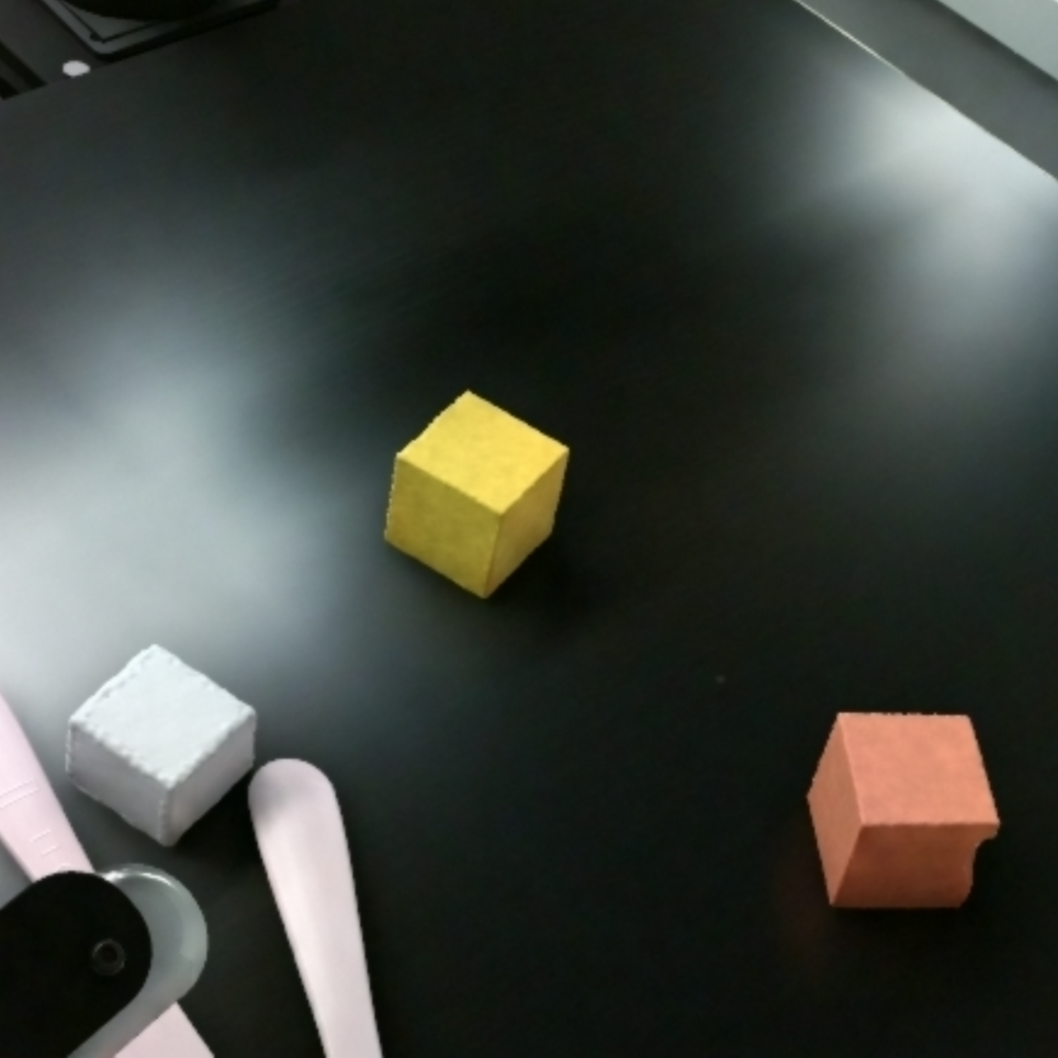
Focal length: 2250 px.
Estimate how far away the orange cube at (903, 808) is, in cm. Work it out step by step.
True size ~ 4.8 cm
Endpoints: (903, 715), (903, 906)
Apparent size = 906 - 715 = 191 px
Depth = focal length * true size / apparent size = 2250 * 4.8 / 191 = 56.5 cm
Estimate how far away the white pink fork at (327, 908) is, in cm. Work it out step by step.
True size ~ 1.9 cm
Endpoints: (282, 920), (357, 901)
Apparent size = sqrt((357 - 282)**2 + (920 - 901)**2) = 77 px
Depth = focal length * true size / apparent size = 2250 * 1.9 / 77 = 55.5 cm
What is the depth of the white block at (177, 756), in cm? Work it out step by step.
True size ~ 4.2 cm
Endpoints: (89, 698), (227, 790)
Apparent size = sqrt((227 - 89)**2 + (790 - 698)**2) = 166 px
Depth = focal length * true size / apparent size = 2250 * 4.2 / 166 = 56.9 cm
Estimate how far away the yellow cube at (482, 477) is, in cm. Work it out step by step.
True size ~ 4.7 cm
Endpoints: (430, 566), (517, 420)
Apparent size = sqrt((517 - 430)**2 + (566 - 420)**2) = 170 px
Depth = focal length * true size / apparent size = 2250 * 4.7 / 170 = 62.2 cm
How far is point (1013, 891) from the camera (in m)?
0.584
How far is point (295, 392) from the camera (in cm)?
67.5
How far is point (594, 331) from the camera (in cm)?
71.7
